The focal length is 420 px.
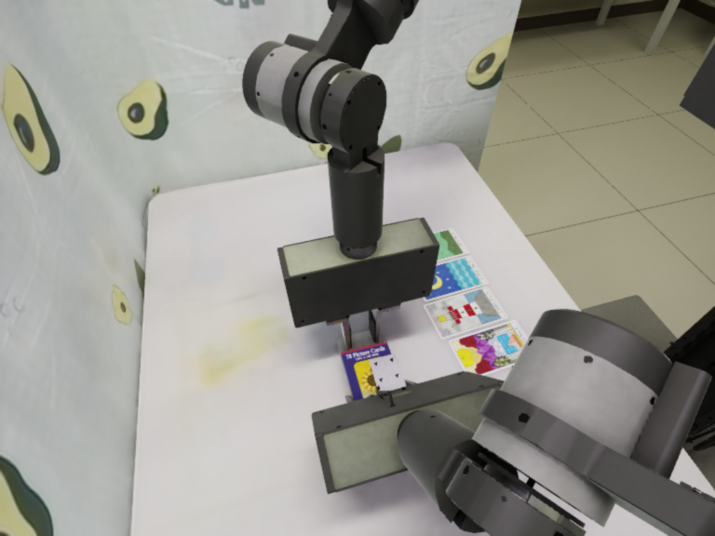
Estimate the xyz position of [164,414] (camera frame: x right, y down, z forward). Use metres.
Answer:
(-0.229, 0.173, 0.499)

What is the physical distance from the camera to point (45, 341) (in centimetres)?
35.9

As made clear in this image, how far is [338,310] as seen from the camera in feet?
1.479

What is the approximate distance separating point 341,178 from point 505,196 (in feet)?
5.474

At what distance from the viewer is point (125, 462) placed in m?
0.447

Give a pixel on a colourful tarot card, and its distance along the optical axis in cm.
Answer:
(473,310), 58.4 cm

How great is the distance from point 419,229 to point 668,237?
1.707 meters

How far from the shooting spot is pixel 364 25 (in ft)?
1.055

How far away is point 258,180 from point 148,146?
0.185 meters

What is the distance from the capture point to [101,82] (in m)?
0.577

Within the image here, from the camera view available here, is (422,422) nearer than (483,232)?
Yes

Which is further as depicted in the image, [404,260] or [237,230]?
[237,230]

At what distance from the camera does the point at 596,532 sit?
41.6cm

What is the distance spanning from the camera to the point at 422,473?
0.241 metres

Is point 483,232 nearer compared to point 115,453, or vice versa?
point 115,453

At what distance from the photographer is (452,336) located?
0.560 metres

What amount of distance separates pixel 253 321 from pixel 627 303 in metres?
0.971

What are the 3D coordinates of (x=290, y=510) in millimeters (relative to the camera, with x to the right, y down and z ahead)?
(-68, 249, 433)
